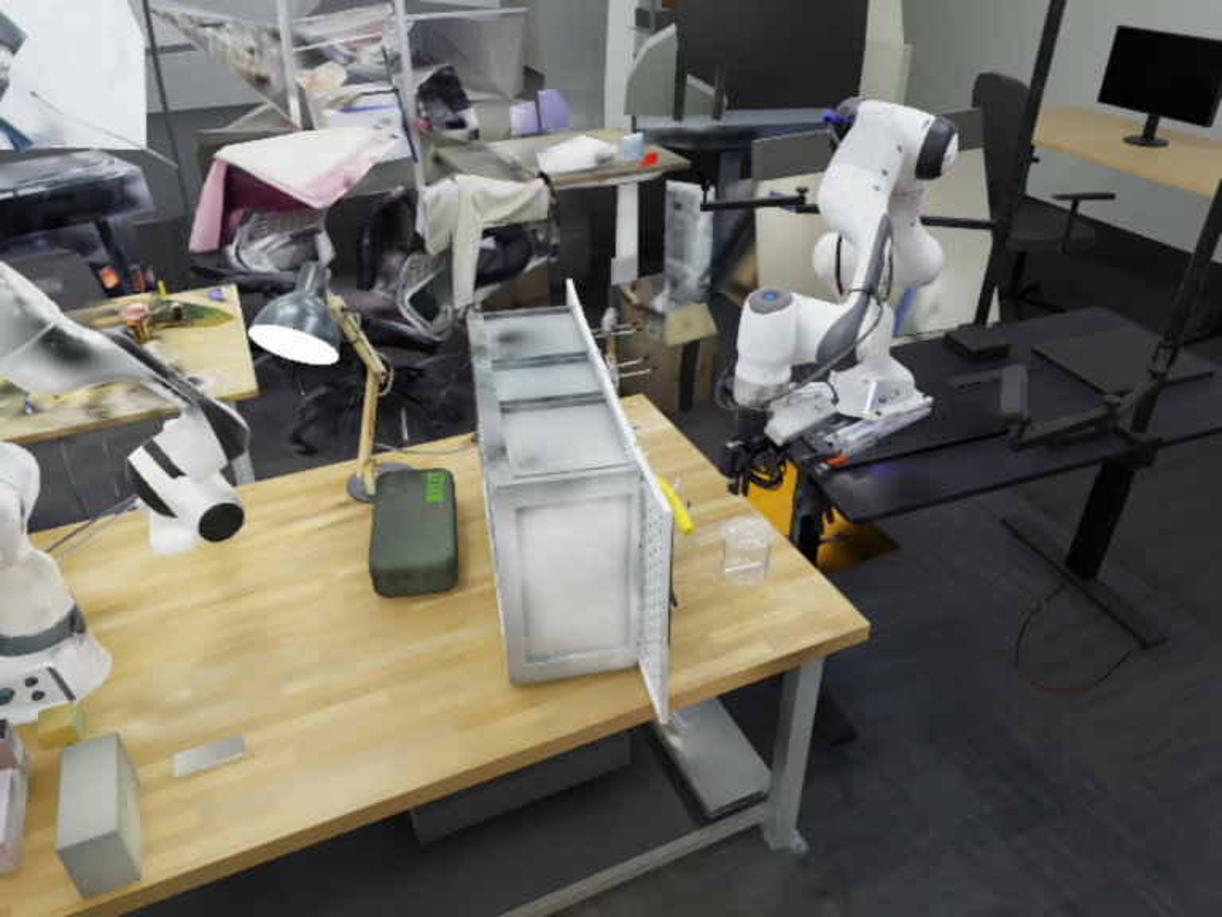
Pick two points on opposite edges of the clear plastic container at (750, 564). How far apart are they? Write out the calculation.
True size ≈ 8.3 cm
Endpoints: (722, 561), (768, 566)
Size in pixels = √((768 - 722)² + (566 - 561)²) = 46 px
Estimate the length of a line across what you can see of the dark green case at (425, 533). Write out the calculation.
True size ≈ 15.7 cm
Endpoints: (371, 533), (456, 533)
Size in pixels = 456 - 371 = 85 px
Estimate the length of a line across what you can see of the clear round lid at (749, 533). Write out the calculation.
True size ≈ 9.1 cm
Endpoints: (722, 533), (772, 533)
Size in pixels = 772 - 722 = 50 px
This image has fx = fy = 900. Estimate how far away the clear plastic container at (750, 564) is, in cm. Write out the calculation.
Depth = focal length × true size / size in pixels = 900 × 8.3 / 46 = 162.4 cm
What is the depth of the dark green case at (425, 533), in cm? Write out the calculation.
Depth = focal length × true size / size in pixels = 900 × 15.7 / 85 = 166.2 cm
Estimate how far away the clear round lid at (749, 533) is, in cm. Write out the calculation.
Depth = focal length × true size / size in pixels = 900 × 9.1 / 50 = 163.8 cm
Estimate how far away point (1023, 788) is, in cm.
214.3
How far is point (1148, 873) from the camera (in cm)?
196.1
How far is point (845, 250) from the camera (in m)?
1.799
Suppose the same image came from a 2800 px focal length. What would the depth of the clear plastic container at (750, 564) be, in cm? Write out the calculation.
Depth = focal length × true size / size in pixels = 2800 × 8.3 / 46 = 505.2 cm
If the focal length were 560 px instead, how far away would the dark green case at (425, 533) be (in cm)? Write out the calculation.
Depth = focal length × true size / size in pixels = 560 × 15.7 / 85 = 103.4 cm
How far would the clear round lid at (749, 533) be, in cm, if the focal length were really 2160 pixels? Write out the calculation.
Depth = focal length × true size / size in pixels = 2160 × 9.1 / 50 = 393.1 cm
